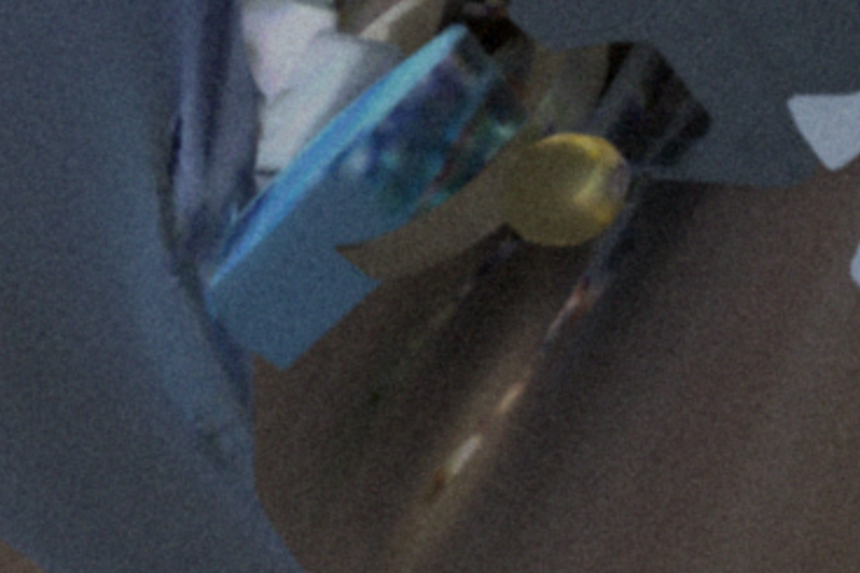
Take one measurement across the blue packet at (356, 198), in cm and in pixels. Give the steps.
True size ≈ 17.6 cm
Opposite edges: (229, 332), (490, 58)
Size in the image = √((490 − 229)² + (332 − 58)²) = 378 px
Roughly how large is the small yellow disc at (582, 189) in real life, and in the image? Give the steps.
True size ≈ 5.4 cm
Opposite edges: (502, 189), (628, 189)
Size in the image = 628 − 502 = 126 px
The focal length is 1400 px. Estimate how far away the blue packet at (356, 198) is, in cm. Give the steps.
Distance = focal length × true size / size in the image = 1400 × 17.6 / 378 = 65.2 cm
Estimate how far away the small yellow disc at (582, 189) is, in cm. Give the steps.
Distance = focal length × true size / size in the image = 1400 × 5.4 / 126 = 60.0 cm
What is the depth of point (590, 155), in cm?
57.5
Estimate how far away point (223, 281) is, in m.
0.647
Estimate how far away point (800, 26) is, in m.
0.478
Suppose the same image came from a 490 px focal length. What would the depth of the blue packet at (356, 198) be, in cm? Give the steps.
Distance = focal length × true size / size in the image = 490 × 17.6 / 378 = 22.8 cm
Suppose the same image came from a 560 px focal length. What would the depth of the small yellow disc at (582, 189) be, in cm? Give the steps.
Distance = focal length × true size / size in the image = 560 × 5.4 / 126 = 24.0 cm
